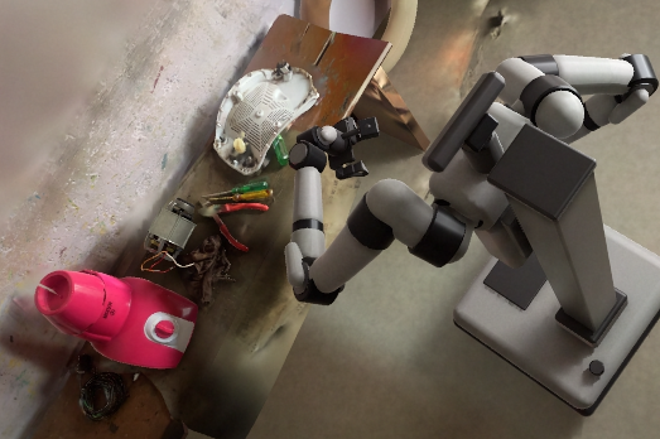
**Question:** How far do you reckon the electric motor @ (163, 226) is from the white slotted plastic cover @ (258, 105)?
(1) 3.28 m (2) 0.84 m (3) 0.42 m (4) 1.66 m
**Answer:** (3) 0.42 m

**Question:** How much does the white slotted plastic cover measure along its longest side?
(1) 0.81 m (2) 0.33 m (3) 1.27 m (4) 0.52 m
**Answer:** (2) 0.33 m

**Question:** Where along the depth axis is the white slotted plastic cover, counting from the camera?
(1) 1.11 m (2) 3.95 m (3) 2.09 m
**Answer:** (3) 2.09 m

